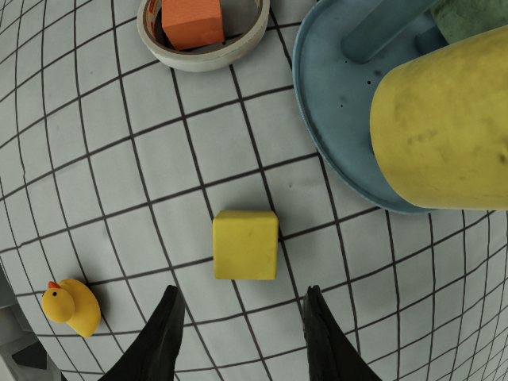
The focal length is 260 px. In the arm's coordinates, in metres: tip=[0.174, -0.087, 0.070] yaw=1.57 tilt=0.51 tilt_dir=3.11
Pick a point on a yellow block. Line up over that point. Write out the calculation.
Yellow block: pixel (255, 240)
Spot straight below the gripper: (245, 264)
Gap right in the image ≈ 0.005 m
Gap up in the image ≈ 0.026 m
Image right, in the arm's axes = (cos(yaw), sin(yaw)) = (cos(1.57), sin(1.57)) = (0.001, 1.000)
Image up, in the arm's axes = (-sin(yaw), cos(yaw)) = (-1.000, 0.001)
Move = gap right × image right + gap up × image up = 0.005 × (0.001, 1.000) + 0.026 × (-1.000, 0.001) = (-0.026, 0.005) m
New position = tip + move = (0.174, -0.087) + (-0.026, 0.005) = (0.148, -0.082) m
Length of the move = √((-0.026)² + 0.005²) = 0.026 m
Lined up already (within 0.02 m)? 0.026 ≥ 0.02, so no
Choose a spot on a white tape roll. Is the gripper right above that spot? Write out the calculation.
White tape roll: pixel (226, 51)
Spot straight below the gripper: (245, 264)
Gap right in the image ≈ -0.012 m
Gap up in the image ≈ 0.133 m
Image right, in the arm's axes = (cos(yaw), sin(yaw)) = (cos(1.57), sin(1.57)) = (0.001, 1.000)
Image up, in the arm's axes = (-sin(yaw), cos(yaw)) = (-1.000, 0.001)
Move = gap right × image right + gap up × image up = -0.012 × (0.001, 1.000) + 0.133 × (-1.000, 0.001) = (-0.133, -0.012) m
New position = tip + move = (0.174, -0.087) + (-0.133, -0.012) = (0.041, -0.099) m
Length of the move = √((-0.133)² + (-0.012)²) = 0.134 m
Lined up (within 0.02 m)? 0.134 ≥ 0.02, so no
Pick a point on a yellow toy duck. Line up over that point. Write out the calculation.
Yellow toy duck: pixel (82, 303)
Spot straight below the gripper: (245, 264)
Gap right in the image ≈ -0.123 m
Gap up in the image ≈ -0.034 m
Image right, in the arm's axes = (cos(yaw), sin(yaw)) = (cos(1.57), sin(1.57)) = (0.001, 1.000)
Image up, in the arm's axes = (-sin(yaw), cos(yaw)) = (-1.000, 0.001)
Move = gap right × image right + gap up × image up = -0.123 × (0.001, 1.000) + (-0.034) × (-1.000, 0.001) = (0.034, -0.123) m
New position = tip + move = (0.174, -0.087) + (0.034, -0.123) = (0.208, -0.210) m
Length of the move = √(0.034² + (-0.123)²) = 0.128 m
Lined up already (within 0.02 m)? 0.128 ≥ 0.02, so no
